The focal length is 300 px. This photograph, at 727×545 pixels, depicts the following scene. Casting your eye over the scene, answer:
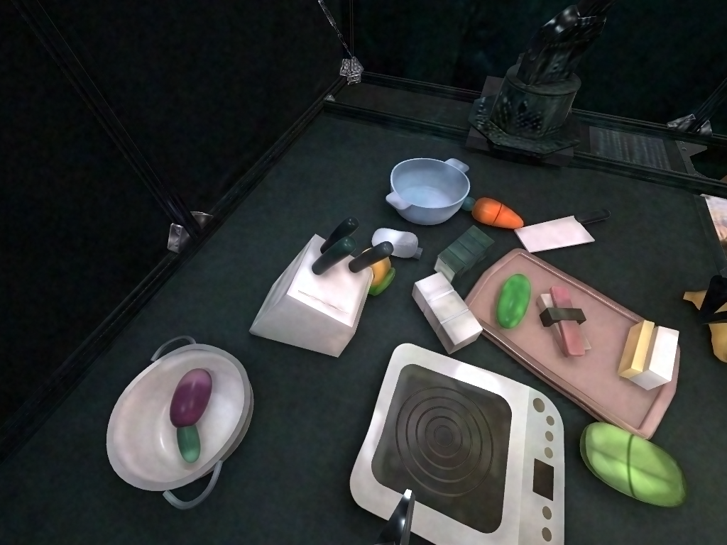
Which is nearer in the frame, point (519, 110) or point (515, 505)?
point (515, 505)

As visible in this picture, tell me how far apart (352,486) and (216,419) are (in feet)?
0.526

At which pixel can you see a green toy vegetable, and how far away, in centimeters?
(627, 450), 28.6 centimeters

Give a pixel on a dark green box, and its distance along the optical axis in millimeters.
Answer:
(454, 255), 410 millimeters

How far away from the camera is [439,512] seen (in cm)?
25.0

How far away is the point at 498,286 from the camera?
40.7cm

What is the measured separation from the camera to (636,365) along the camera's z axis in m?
0.321

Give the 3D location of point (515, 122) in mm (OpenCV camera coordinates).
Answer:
(274, -270, 540)

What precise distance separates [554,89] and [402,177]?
0.293 m

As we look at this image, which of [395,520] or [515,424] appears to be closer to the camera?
[395,520]

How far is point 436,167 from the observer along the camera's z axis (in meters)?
0.506

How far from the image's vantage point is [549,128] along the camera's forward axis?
0.540 meters

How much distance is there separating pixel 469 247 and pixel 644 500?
0.977 feet

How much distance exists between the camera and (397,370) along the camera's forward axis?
316mm

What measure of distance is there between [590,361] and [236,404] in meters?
0.403

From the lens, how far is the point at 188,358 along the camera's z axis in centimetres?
32.2

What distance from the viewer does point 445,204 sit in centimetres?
50.8

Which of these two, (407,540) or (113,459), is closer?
(407,540)

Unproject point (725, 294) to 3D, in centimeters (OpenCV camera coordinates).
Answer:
(41.0, 2.4, 33.9)

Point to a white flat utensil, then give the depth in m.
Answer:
[568, 237], 0.460 m
